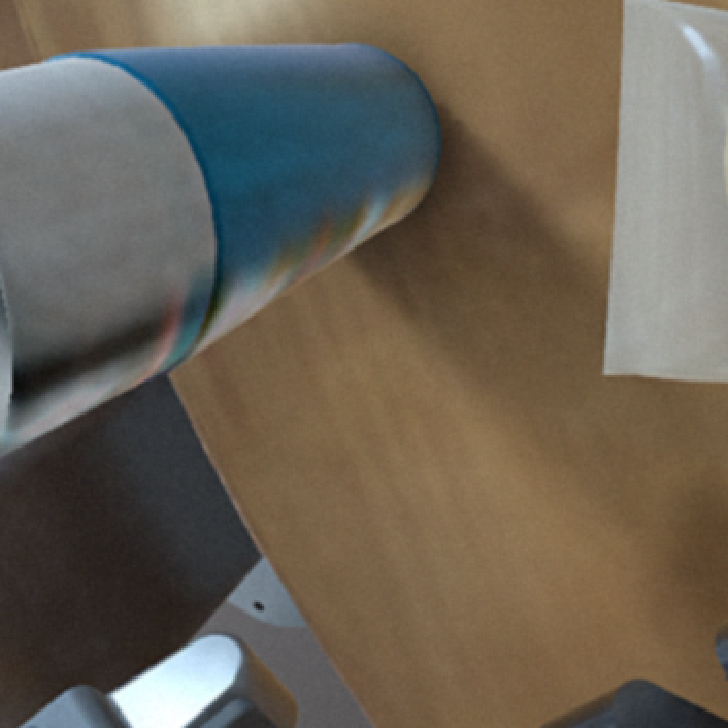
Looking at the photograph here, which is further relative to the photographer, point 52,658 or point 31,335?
point 52,658

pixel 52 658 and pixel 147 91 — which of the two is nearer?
pixel 147 91

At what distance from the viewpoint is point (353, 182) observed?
132 mm

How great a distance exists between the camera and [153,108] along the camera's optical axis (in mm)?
91

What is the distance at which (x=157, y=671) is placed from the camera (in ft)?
0.386

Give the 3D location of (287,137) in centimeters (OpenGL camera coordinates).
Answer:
(-1.2, 3.3, -11.2)

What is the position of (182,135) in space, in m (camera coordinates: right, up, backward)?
(-0.023, 0.028, -0.092)

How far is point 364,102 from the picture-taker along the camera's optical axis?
0.139 metres

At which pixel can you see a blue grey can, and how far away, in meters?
(339,139), 0.127 meters

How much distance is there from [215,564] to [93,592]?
0.293ft

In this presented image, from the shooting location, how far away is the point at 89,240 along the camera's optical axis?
0.256ft

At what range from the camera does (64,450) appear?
14.57 inches

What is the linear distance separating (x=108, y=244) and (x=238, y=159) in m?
0.026

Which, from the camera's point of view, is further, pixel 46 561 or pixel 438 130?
pixel 46 561

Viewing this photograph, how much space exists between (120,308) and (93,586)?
0.319 m

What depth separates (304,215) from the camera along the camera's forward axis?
11.7 centimetres

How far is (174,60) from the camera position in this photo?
102 mm

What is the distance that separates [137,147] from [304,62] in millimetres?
56
